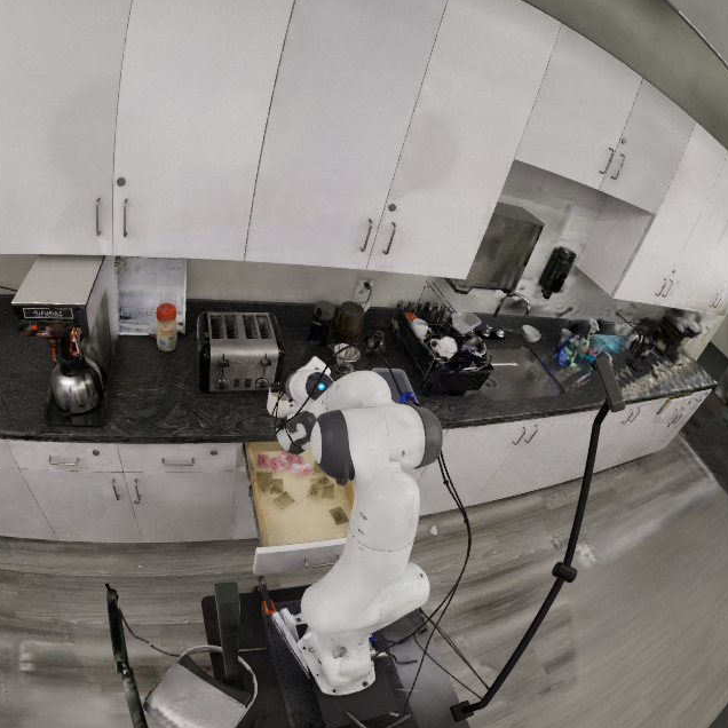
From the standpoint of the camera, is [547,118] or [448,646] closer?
[547,118]

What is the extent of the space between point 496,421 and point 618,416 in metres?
1.049

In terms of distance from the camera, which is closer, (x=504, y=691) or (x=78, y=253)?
(x=78, y=253)

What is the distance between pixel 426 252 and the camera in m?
1.430

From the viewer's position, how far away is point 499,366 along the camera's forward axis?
2284 mm

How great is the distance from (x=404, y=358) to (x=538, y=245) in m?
0.901

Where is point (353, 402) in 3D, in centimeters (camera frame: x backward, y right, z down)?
(-74.4, -1.8, 6.5)

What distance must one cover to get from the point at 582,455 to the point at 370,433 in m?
2.226

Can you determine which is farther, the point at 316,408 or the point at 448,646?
the point at 448,646

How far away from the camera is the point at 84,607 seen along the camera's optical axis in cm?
140.1

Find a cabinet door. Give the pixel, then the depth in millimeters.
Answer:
(343, 116), 1042 millimeters

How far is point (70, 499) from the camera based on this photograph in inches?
52.17

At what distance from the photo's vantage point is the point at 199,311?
5.469 feet

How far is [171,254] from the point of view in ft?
3.796

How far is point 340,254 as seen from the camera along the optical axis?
133.9 cm

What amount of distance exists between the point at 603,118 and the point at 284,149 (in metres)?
1.149

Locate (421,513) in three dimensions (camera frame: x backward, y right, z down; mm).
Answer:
(-2152, 297, 771)

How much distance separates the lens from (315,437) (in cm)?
66.8
